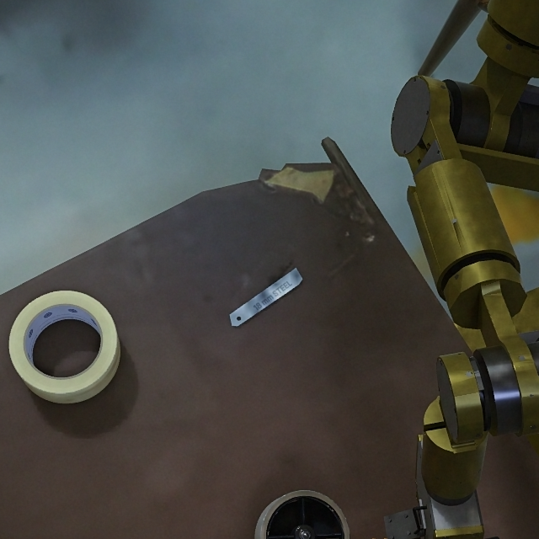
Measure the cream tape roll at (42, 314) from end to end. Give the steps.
Actual span ≈ 11.6 cm
Endpoints: (40, 296), (90, 397)
Apparent span = √((90 − 40)² + (397 − 296)²) = 113 px
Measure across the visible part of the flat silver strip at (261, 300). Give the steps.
Actual span ≈ 9.3 cm
Endpoints: (231, 322), (299, 274)
Apparent span = √((299 − 231)² + (322 − 274)²) = 83 px
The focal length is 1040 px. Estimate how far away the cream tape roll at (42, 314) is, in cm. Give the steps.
Distance = focal length × actual span / apparent span = 1040 × 11.6 / 113 = 106.8 cm
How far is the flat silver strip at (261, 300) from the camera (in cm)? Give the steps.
Distance = focal length × actual span / apparent span = 1040 × 9.3 / 83 = 116.5 cm
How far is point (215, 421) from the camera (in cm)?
108.6
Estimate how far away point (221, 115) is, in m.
2.028
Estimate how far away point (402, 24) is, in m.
2.125
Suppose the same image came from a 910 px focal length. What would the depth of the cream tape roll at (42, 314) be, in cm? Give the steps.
Distance = focal length × actual span / apparent span = 910 × 11.6 / 113 = 93.4 cm
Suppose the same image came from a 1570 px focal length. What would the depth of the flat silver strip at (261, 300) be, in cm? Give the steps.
Distance = focal length × actual span / apparent span = 1570 × 9.3 / 83 = 175.9 cm
